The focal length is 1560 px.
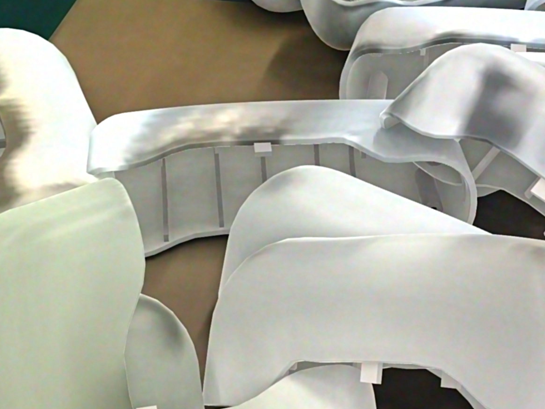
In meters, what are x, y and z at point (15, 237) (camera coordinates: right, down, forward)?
(-0.042, 0.005, 0.253)

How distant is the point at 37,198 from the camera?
0.359 m

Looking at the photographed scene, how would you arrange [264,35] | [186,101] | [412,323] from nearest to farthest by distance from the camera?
[412,323]
[186,101]
[264,35]

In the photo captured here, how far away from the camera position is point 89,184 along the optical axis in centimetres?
26.9

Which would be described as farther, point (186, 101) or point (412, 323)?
point (186, 101)

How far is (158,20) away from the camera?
0.482 metres

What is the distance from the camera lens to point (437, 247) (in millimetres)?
290

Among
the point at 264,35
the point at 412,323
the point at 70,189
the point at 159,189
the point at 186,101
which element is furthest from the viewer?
the point at 264,35

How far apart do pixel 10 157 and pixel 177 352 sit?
85mm

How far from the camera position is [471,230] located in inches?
13.14

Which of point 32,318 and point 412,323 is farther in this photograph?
point 412,323

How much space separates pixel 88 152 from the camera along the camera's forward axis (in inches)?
14.85

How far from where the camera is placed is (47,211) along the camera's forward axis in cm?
25.8

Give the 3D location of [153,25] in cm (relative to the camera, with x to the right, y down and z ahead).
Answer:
(-3.6, -5.5, 47.9)

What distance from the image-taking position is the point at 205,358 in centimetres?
35.7

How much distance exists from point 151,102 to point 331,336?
161 mm

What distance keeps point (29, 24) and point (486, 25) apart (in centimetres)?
15.8

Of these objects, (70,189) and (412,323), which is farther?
(70,189)

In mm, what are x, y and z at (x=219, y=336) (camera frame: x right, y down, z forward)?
(-11, 27, 322)

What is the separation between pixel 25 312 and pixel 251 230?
104 millimetres

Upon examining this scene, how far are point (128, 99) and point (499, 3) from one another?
0.372 ft

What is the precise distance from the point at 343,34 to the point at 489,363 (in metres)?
0.187

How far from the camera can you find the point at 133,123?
382mm
